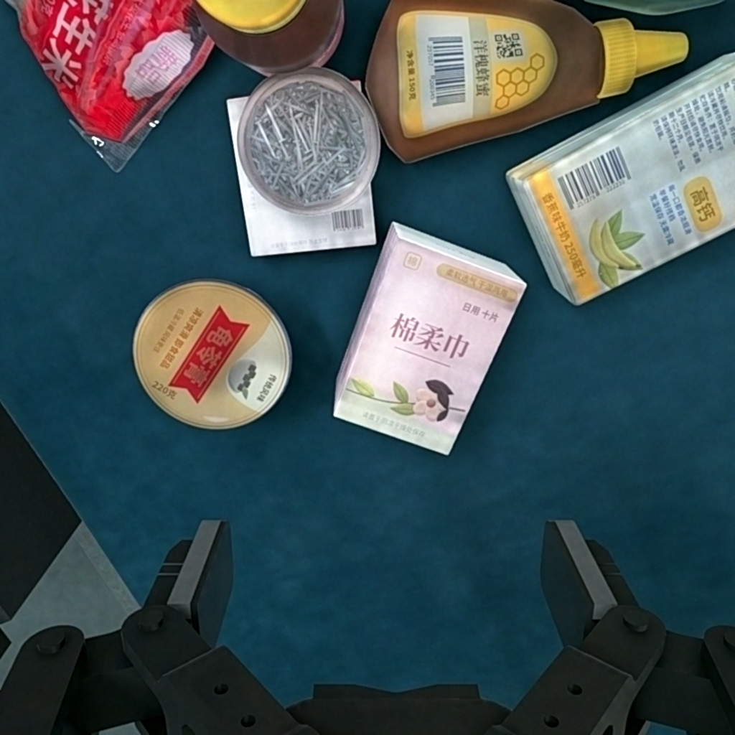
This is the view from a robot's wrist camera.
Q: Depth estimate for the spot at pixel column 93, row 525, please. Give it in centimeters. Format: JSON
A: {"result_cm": 42}
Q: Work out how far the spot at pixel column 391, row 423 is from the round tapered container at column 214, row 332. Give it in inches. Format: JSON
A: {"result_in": 4}
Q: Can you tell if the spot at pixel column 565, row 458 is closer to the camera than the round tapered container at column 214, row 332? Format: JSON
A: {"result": false}
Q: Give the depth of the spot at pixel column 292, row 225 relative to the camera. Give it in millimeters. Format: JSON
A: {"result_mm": 347}
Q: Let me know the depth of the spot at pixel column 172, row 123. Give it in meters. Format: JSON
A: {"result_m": 0.35}
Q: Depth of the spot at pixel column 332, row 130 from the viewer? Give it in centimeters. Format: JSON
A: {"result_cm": 31}
